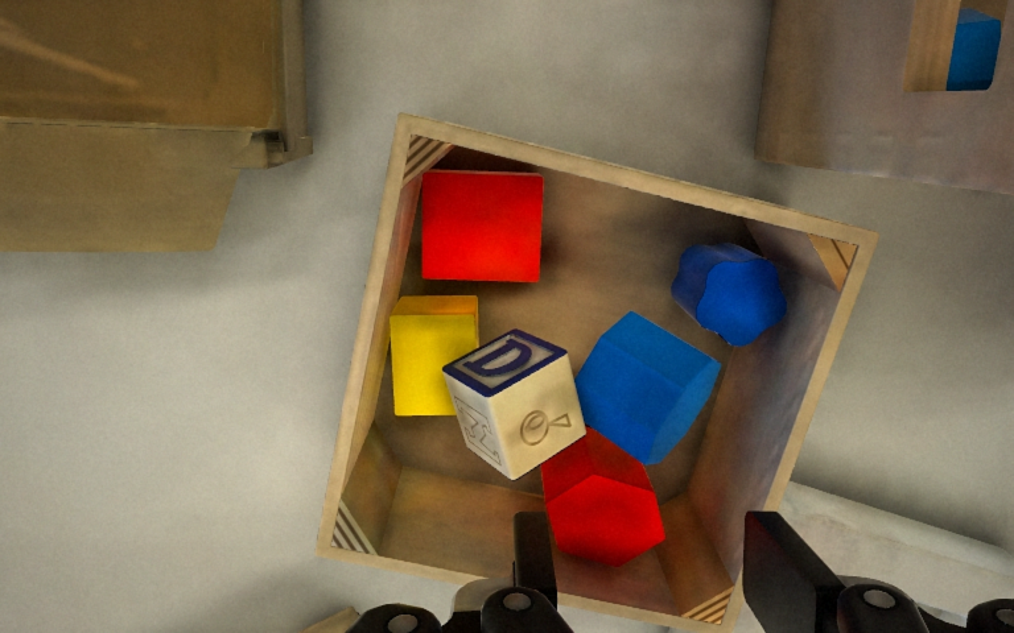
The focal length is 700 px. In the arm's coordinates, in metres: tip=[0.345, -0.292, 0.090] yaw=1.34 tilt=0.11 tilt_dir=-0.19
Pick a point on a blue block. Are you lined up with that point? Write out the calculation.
Blue block: pixel (663, 396)
Spot straight below the gripper: (600, 423)
Offset right in the picture ≈ 0.013 m
Offset up in the picture ≈ 0.020 m
Picture right, in the arm's axes = (cos(yaw), sin(yaw)) = (cos(1.34), sin(1.34)) = (0.229, 0.973)
Picture up, in the arm's axes = (-sin(yaw), cos(yaw)) = (-0.973, 0.229)
Move = offset right · picture right + offset up · picture up = 0.013 · (0.229, 0.973) + 0.020 · (-0.973, 0.229) = (-0.016, 0.017) m
Goal = tip + move = (0.345, -0.292) + (-0.016, 0.017) = (0.329, -0.275) m
Distance to move = √((-0.016)² + 0.017²) = 0.023 m
Lined up (within 0.02 m)? 0.023 ≥ 0.02, so no
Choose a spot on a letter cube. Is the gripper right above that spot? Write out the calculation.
Letter cube: pixel (526, 372)
Spot straight below the gripper: (600, 423)
Offset right in the picture ≈ -0.026 m
Offset up in the picture ≈ 0.027 m
Picture right, in the arm's axes = (cos(yaw), sin(yaw)) = (cos(1.34), sin(1.34)) = (0.229, 0.973)
Picture up, in the arm's axes = (-sin(yaw), cos(yaw)) = (-0.973, 0.229)
Move = offset right · picture right + offset up · picture up = -0.026 · (0.229, 0.973) + 0.027 · (-0.973, 0.229) = (-0.032, -0.019) m
Goal = tip + move = (0.345, -0.292) + (-0.032, -0.019) = (0.313, -0.311) m
Distance to move = √((-0.032)² + (-0.019)²) = 0.037 m
Lined up (within 0.02 m)? 0.037 ≥ 0.02, so no
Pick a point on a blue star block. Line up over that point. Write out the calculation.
Blue star block: pixel (726, 301)
Spot straight below the gripper: (600, 423)
Offset right in the picture ≈ 0.037 m
Offset up in the picture ≈ 0.042 m
Picture right, in the arm's axes = (cos(yaw), sin(yaw)) = (cos(1.34), sin(1.34)) = (0.229, 0.973)
Picture up, in the arm's axes = (-sin(yaw), cos(yaw)) = (-0.973, 0.229)
Move = offset right · picture right + offset up · picture up = 0.037 · (0.229, 0.973) + 0.042 · (-0.973, 0.229) = (-0.032, 0.046) m
Goal = tip + move = (0.345, -0.292) + (-0.032, 0.046) = (0.313, -0.246) m
Distance to move = √((-0.032)² + 0.046²) = 0.056 m
Lined up before the move (within 0.02 m)? 0.056 ≥ 0.02, so no
